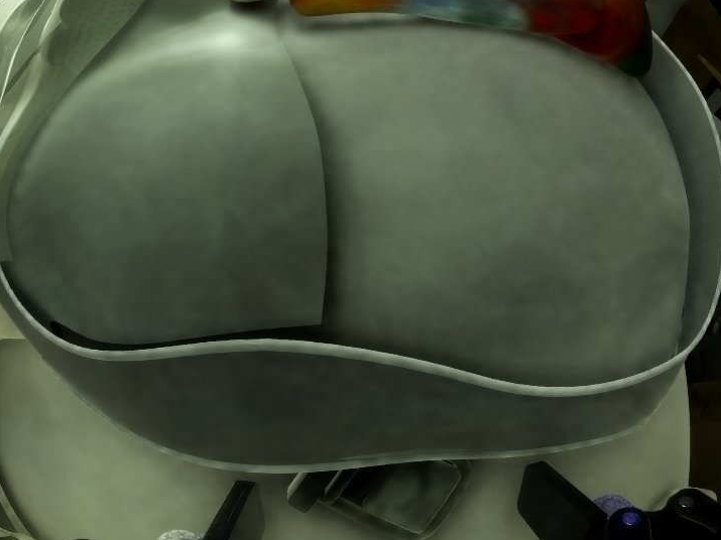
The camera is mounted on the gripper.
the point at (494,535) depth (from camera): 86 mm
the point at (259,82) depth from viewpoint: 60 mm
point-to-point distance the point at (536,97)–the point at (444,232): 51 mm
